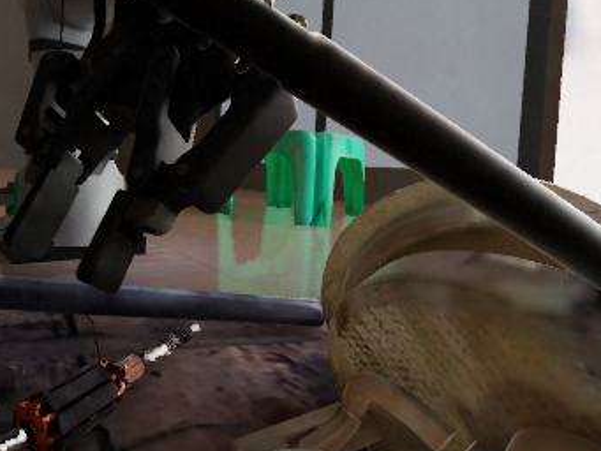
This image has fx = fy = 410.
Looking through the camera, the motor armature at pixel [66, 411] is about 140 mm away.
Measured in 3D, the distance from the green plastic stool at pixel [298, 161] to the motor armature at pixel [66, 411] is 853 mm.
For the spot at pixel [141, 325] versus the green plastic stool at pixel [298, 161], the deeper object is the green plastic stool at pixel [298, 161].
The distance from the camera to the spot at pixel [533, 289] is 103 mm.
From the viewpoint of this photo, the spot at pixel [298, 391] is 235 mm away.
Weighing the spot at pixel [115, 252] against the spot at pixel [547, 428] for camera distance, the nearer is the spot at pixel [547, 428].
By my estimate, the spot at pixel [385, 383] is 123 mm from the camera.
